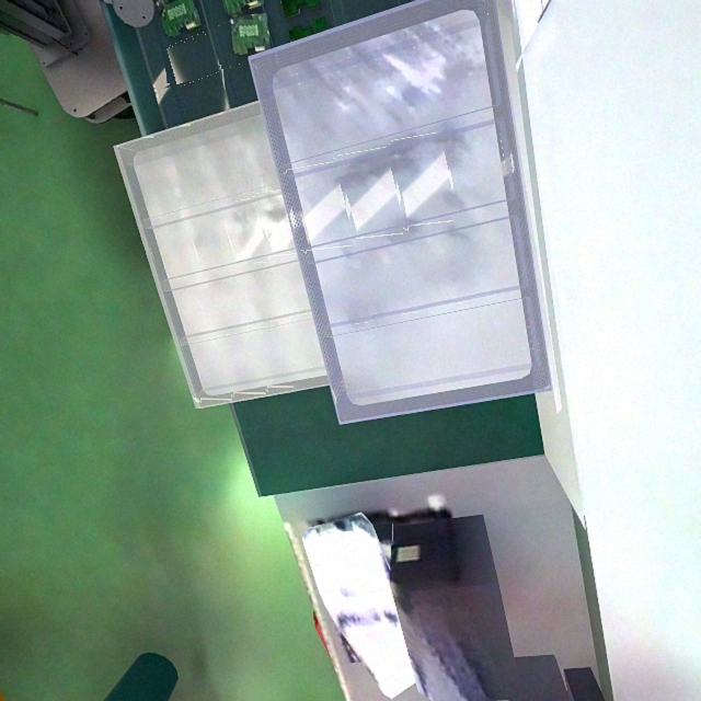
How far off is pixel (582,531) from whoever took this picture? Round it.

1.3 m.

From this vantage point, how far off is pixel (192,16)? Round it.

1.0 m.

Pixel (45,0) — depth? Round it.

1.4 m.

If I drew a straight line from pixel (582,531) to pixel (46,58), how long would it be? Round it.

2.1 m.

